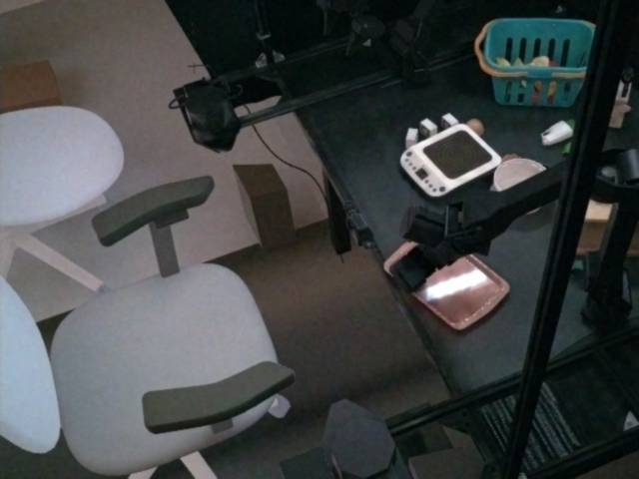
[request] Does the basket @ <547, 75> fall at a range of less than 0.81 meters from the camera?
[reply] no
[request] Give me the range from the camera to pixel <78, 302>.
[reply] approx. 2.59 meters
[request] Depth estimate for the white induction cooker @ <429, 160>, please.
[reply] approx. 1.74 meters
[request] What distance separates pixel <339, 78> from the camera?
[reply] approx. 1.99 meters
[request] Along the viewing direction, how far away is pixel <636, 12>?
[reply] approx. 0.59 meters
